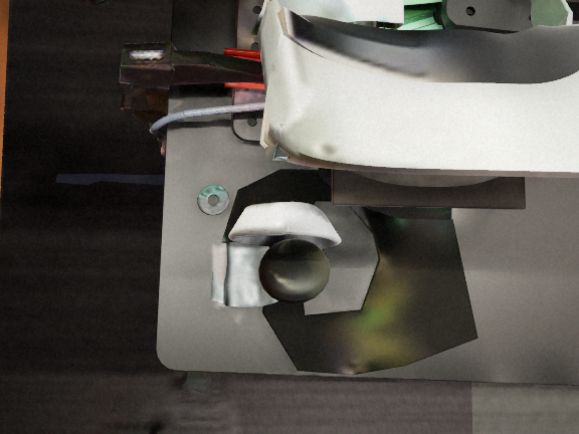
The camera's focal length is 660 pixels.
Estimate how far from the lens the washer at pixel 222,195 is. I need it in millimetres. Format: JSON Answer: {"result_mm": 436}
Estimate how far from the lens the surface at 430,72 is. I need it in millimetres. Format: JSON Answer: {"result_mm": 244}
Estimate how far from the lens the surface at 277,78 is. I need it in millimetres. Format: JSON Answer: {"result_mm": 248}
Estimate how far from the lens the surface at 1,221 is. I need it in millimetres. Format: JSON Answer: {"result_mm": 1222}
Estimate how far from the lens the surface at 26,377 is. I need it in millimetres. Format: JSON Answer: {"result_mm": 1200}
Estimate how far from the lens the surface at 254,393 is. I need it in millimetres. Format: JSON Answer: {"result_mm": 1254}
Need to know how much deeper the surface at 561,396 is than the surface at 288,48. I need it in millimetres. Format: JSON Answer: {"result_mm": 1075}
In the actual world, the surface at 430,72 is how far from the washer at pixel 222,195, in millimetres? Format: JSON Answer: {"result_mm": 218}
